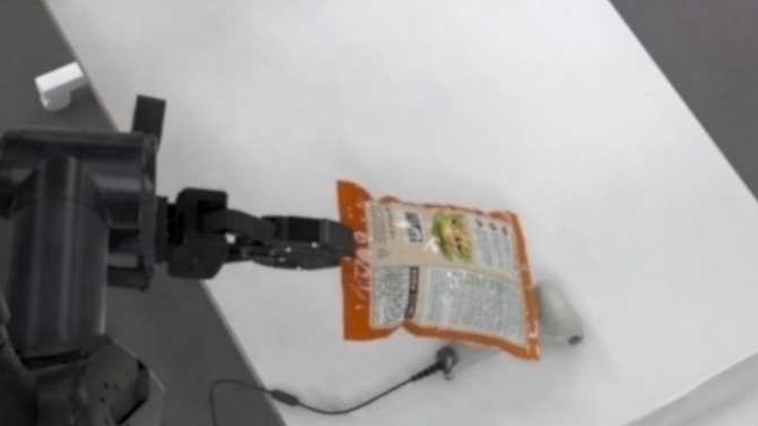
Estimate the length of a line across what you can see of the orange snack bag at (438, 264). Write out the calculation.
True size ~ 13.6 cm
Endpoints: (430, 338), (445, 203)
Size in pixels = sqrt((445 - 430)**2 + (338 - 203)**2) = 136 px
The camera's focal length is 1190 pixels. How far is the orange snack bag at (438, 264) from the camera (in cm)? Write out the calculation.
Depth = focal length * true size / size in pixels = 1190 * 13.6 / 136 = 119.0 cm
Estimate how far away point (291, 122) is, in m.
1.346
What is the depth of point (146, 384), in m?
0.851
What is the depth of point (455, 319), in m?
1.116
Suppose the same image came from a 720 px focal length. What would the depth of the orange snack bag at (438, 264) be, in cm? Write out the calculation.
Depth = focal length * true size / size in pixels = 720 * 13.6 / 136 = 72.0 cm
